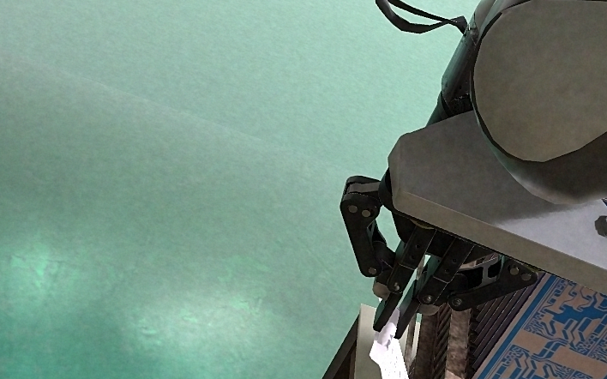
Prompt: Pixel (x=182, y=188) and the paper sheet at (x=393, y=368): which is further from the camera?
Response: pixel (x=182, y=188)

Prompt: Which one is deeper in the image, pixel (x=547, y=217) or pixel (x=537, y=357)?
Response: pixel (x=537, y=357)

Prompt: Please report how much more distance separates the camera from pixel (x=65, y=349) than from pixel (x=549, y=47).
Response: 1662 millimeters

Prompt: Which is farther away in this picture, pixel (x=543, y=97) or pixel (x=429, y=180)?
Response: pixel (x=429, y=180)

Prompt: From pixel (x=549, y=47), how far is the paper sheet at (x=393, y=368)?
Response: 380 millimeters

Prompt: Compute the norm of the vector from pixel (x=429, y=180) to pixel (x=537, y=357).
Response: 325 millimeters

